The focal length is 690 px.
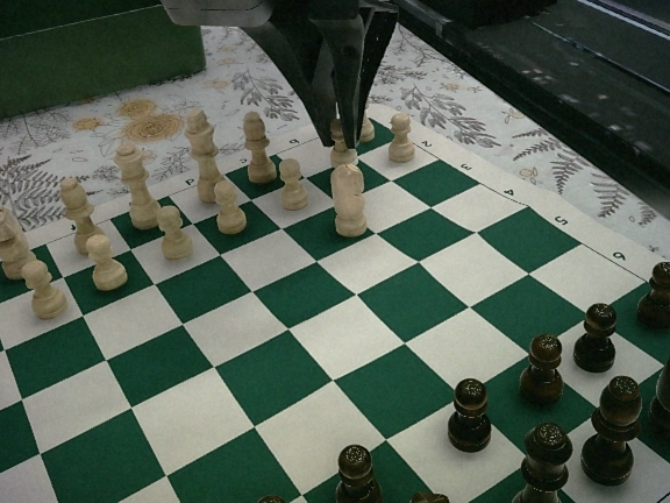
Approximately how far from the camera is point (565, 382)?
0.904ft

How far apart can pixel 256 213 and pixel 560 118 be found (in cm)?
22.7

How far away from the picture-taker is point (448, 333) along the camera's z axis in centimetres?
30.3

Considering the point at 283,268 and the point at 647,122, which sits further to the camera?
the point at 647,122

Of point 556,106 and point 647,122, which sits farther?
point 556,106

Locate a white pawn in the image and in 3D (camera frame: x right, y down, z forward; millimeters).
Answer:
(106, 282), at (-114, 15, 343)

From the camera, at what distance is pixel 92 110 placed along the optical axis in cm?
53.2

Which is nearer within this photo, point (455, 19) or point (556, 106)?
point (556, 106)

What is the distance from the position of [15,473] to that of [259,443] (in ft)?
0.305

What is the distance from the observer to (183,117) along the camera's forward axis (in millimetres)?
507

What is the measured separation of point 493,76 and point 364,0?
0.871 feet

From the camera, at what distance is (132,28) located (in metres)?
0.528

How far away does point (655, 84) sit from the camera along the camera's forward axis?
467 mm

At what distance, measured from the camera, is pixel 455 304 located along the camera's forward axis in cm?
31.7

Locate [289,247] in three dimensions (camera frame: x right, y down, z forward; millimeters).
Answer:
(-24, -2, 364)

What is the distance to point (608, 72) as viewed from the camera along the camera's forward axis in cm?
49.1

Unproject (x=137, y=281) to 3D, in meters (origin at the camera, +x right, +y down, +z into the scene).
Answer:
(-0.101, 0.015, 0.353)

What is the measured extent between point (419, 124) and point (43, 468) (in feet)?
1.009
